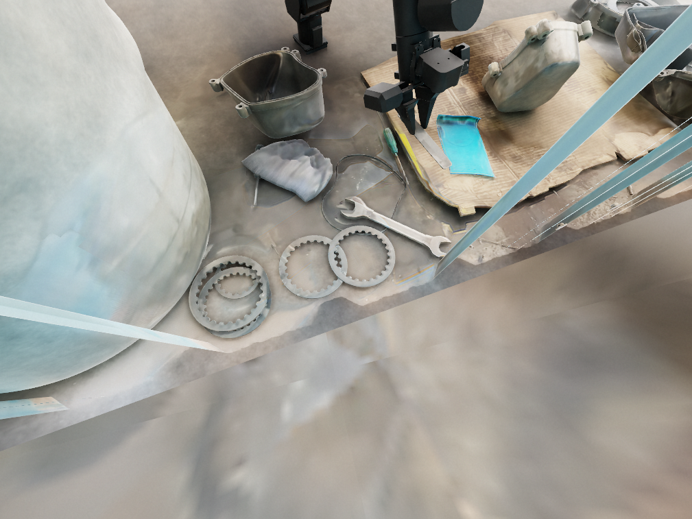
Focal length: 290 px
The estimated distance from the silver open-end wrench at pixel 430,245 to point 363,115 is 0.338 m.
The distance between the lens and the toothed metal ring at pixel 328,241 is 0.525 m.
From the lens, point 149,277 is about 0.369 m away.
